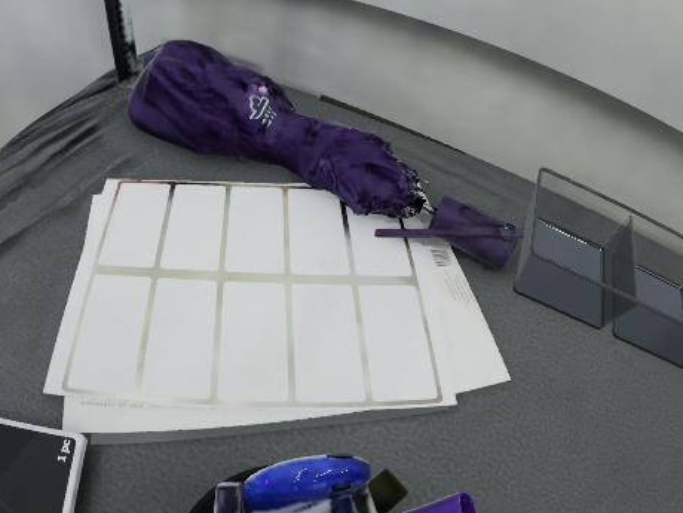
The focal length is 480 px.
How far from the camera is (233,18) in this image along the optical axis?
0.509 m

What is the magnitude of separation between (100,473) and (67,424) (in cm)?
3.9

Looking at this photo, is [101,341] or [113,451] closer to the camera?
[113,451]

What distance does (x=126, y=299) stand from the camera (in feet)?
1.066

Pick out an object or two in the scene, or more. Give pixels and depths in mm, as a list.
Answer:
- white label sheets (327,341): 336 mm
- purple umbrella (170,89): 389 mm
- clear divided tray (569,250): 442 mm

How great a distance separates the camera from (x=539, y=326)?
0.381 metres

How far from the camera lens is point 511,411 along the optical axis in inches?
12.85

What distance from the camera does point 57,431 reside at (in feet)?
0.786

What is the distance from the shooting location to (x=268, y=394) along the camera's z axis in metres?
0.302

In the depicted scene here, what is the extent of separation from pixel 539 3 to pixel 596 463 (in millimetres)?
369

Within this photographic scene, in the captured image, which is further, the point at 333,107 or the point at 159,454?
the point at 333,107

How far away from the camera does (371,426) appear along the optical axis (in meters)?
0.305

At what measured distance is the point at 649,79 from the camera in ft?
1.175

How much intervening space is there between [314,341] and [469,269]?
0.156 m

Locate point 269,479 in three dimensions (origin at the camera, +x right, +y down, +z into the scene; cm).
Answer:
(-1.5, 5.3, 10.6)

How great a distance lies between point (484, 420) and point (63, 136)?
18.17 inches

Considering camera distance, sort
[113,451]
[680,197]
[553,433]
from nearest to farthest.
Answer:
[113,451]
[553,433]
[680,197]

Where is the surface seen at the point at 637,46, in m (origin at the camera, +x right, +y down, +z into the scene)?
(0.270, -0.172, 0.345)
